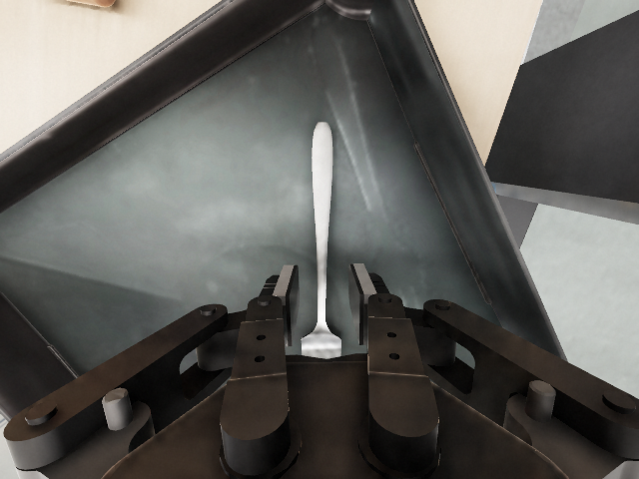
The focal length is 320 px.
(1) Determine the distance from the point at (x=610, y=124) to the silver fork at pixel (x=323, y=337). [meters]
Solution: 0.258 metres
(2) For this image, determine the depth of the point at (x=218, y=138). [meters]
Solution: 0.169 metres
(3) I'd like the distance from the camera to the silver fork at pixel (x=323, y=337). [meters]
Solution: 0.191 metres
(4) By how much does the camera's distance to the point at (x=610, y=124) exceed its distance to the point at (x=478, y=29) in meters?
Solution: 0.074 metres
